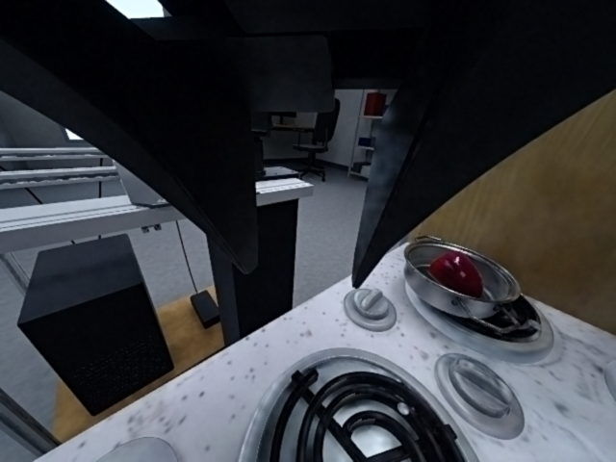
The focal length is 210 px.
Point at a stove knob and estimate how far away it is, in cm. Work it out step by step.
Position in the image: (472, 380)
Edges: (465, 401), (493, 373)
Size in the image = sqrt((493 - 465)^2 + (401 - 373)^2) = 40 px
Real size: about 2.8 cm
Distance from the camera = focal length * real size / size in the image = 210 * 2.8 / 40 = 14.7 cm
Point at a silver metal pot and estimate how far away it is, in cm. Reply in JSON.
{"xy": [494, 283], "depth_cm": 21.6}
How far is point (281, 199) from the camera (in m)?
0.350
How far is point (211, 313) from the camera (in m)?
0.679
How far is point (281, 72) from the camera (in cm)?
6.4
